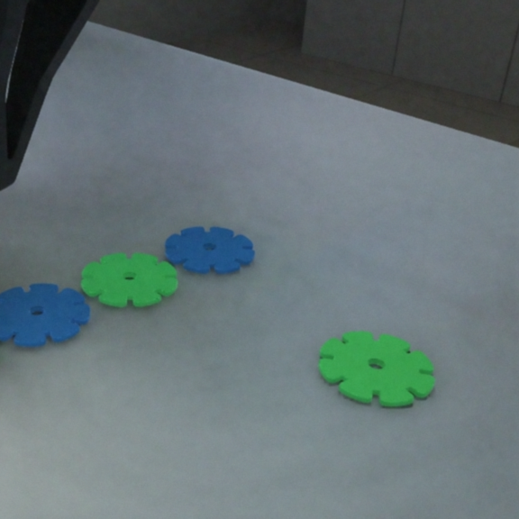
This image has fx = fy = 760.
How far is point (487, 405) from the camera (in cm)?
21.1
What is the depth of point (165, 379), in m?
0.217
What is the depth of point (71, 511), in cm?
17.5
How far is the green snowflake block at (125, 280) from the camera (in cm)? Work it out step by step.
Physical size ≈ 3.2 cm
Edge pixels: (81, 280), (177, 280)
Size in the image = 177 - 81 = 96 px
Distance from the camera = focal length × physical size / size in the image = 760 × 3.2 / 96 = 25.3 cm
